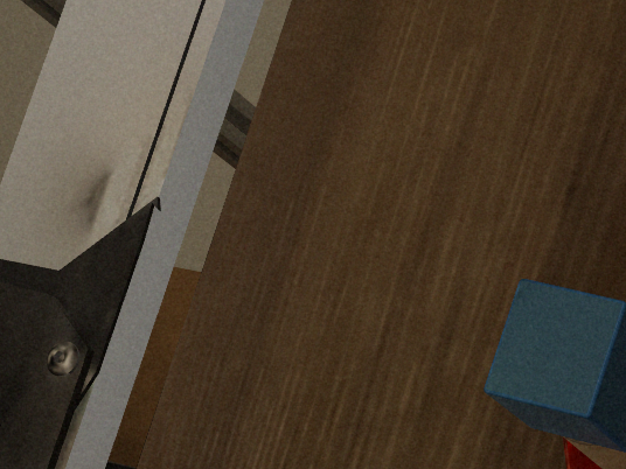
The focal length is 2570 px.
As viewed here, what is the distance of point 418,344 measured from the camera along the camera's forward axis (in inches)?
28.21

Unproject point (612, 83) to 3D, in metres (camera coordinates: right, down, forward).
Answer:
(0.084, -0.042, 0.718)

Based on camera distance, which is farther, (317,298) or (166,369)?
(166,369)

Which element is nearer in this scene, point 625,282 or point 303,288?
point 625,282

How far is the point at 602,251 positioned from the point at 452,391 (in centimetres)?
5.6

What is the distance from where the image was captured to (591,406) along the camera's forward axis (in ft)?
1.895

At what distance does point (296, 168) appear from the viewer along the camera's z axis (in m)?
0.756

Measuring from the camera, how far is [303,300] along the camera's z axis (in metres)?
0.739

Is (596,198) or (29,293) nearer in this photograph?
(596,198)

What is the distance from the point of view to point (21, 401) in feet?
2.557

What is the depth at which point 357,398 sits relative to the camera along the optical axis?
2.360 feet

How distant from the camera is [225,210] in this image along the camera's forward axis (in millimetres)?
762

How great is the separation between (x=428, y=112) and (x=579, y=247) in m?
0.067

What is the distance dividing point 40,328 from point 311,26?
0.408 feet

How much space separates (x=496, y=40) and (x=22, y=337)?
0.173 metres

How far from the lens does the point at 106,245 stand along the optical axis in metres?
0.791

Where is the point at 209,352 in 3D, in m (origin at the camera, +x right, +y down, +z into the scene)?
(-0.030, 0.034, 0.747)
